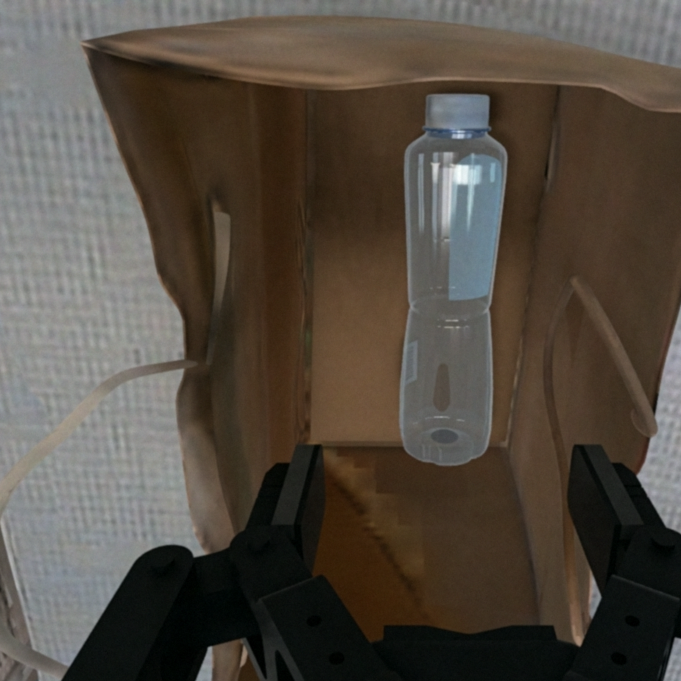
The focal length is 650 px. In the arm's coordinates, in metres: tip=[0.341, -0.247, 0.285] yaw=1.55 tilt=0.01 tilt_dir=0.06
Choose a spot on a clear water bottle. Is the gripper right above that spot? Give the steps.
Clear water bottle: at (455, 238)
Spot straight below the gripper: (425, 255)
Error right in the picture ≈ 0.017 m
Error up in the picture ≈ 0.011 m
Picture right, in the arm's axes = (cos(yaw), sin(yaw)) = (cos(1.55), sin(1.55)) = (0.021, 1.000)
Picture up, in the arm's axes = (-sin(yaw), cos(yaw)) = (-1.000, 0.021)
Move = error right × picture right + error up × picture up = 0.017 × (0.021, 1.000) + 0.011 × (-1.000, 0.021) = (-0.011, 0.017) m
Goal = tip + move = (0.341, -0.247) + (-0.011, 0.017) = (0.330, -0.230) m
Distance to move = √((-0.011)² + 0.017²) = 0.02025 m
Lined up (within 0.02 m)? 0.02025 ≥ 0.02, so no
